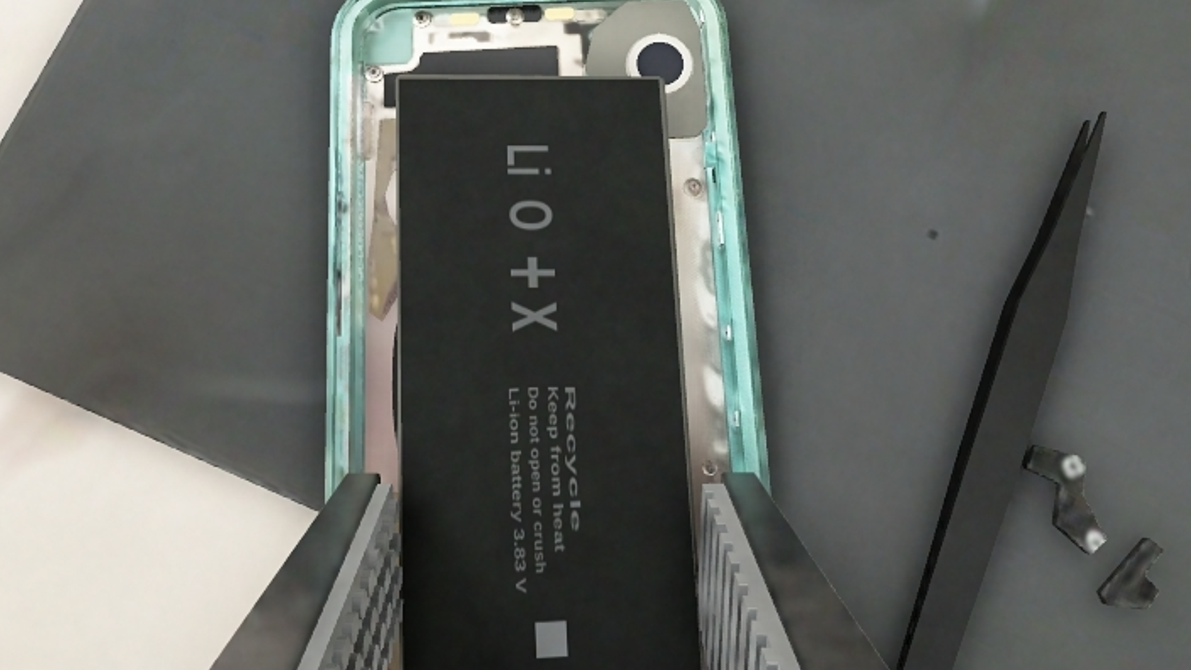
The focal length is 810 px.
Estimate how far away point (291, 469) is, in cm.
14.4
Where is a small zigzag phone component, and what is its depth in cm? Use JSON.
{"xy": [1073, 527], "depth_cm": 14.0}
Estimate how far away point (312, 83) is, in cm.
15.8
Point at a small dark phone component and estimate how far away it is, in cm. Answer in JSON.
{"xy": [1117, 587], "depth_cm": 13.8}
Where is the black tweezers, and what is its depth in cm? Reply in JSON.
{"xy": [941, 635], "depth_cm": 13.5}
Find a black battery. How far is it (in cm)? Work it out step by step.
Location: (594, 391)
Endpoints: (397, 407), (686, 405)
Apparent size = √((686 - 397)² + (407 - 405)²) = 289 px
True size ≈ 4.3 cm
Depth = focal length × true size / apparent size = 810 × 4.3 / 289 = 12.1 cm
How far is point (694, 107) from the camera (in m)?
0.153
